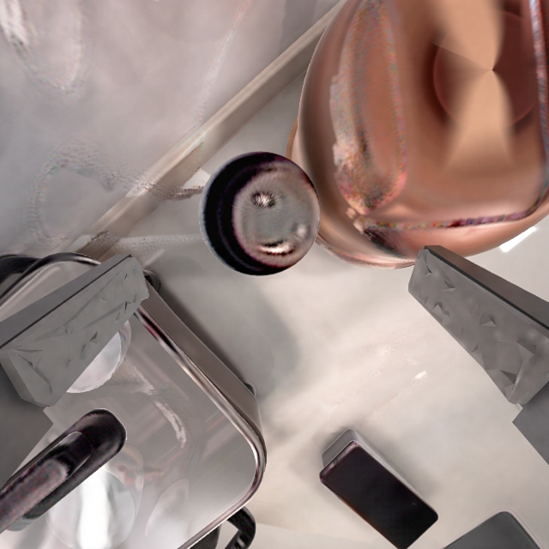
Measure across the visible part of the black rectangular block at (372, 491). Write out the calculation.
True size ≈ 16.8 cm
Opposite edges: (333, 457), (422, 534)
Apparent size = √((422 − 333)² + (534 − 457)²) = 118 px
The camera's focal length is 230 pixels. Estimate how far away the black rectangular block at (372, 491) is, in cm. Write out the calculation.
Depth = focal length × true size ÷ apparent size = 230 × 16.8 ÷ 118 = 32.7 cm
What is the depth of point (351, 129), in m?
0.141
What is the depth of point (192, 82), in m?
0.227
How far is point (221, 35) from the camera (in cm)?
20.8
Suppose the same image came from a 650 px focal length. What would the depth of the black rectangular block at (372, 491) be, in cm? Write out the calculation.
Depth = focal length × true size ÷ apparent size = 650 × 16.8 ÷ 118 = 92.5 cm
